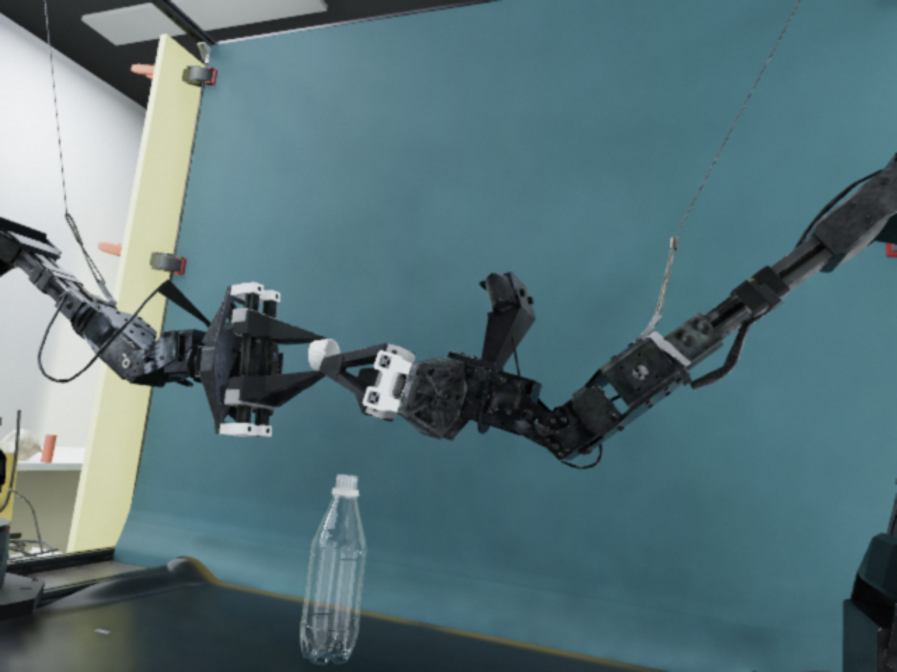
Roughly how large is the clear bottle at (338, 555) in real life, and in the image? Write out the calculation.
Physical span ≈ 20.4 cm
Opposite edges: (324, 664), (349, 474)
Apparent span = √((349 − 324)² + (664 − 474)²) = 192 px
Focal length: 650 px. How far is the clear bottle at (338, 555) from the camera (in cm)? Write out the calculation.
Depth = focal length × physical span ÷ apparent span = 650 × 20.4 ÷ 192 = 69.1 cm
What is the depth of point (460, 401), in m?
0.545
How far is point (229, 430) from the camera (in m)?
0.622
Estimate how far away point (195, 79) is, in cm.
129.2
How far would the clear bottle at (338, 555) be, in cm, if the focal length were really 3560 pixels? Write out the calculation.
Depth = focal length × physical span ÷ apparent span = 3560 × 20.4 ÷ 192 = 378.2 cm
